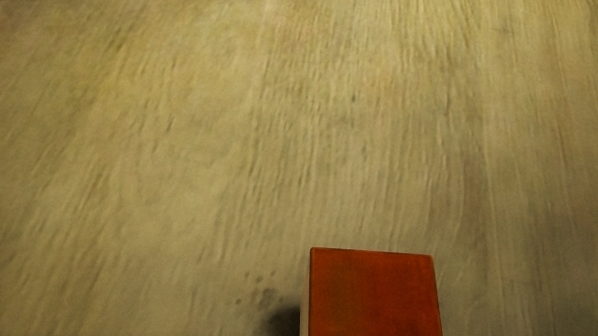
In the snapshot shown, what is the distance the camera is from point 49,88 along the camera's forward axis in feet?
0.953

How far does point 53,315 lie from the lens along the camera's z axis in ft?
0.729

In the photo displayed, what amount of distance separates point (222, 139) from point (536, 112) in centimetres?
14.8

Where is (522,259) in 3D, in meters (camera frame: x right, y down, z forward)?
(0.087, 0.036, 0.253)

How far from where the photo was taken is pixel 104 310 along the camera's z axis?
0.225 m

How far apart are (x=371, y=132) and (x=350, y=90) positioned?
2.7 cm

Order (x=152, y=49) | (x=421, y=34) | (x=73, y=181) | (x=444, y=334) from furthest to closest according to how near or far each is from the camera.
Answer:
(x=421, y=34)
(x=152, y=49)
(x=73, y=181)
(x=444, y=334)

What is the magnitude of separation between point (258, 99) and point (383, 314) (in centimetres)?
13.7

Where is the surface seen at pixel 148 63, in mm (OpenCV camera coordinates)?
(-71, -49, 306)

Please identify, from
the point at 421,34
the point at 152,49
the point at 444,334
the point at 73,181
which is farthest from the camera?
the point at 421,34

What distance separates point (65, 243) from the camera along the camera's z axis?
0.241 meters

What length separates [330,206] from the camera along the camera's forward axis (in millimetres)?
261

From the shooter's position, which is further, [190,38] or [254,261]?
[190,38]

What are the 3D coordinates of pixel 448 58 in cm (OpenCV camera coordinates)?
(7.5, -5.5, 32.6)

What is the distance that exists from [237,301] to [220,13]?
16.4 centimetres

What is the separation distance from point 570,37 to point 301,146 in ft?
0.551

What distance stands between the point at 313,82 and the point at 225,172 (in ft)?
0.223

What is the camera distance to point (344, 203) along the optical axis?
0.263m

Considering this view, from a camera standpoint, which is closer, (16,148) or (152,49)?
(16,148)

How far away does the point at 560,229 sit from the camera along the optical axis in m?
0.264

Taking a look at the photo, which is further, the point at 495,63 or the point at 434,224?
the point at 495,63

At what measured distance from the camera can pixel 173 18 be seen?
1.079ft

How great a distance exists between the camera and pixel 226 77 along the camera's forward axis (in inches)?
11.99
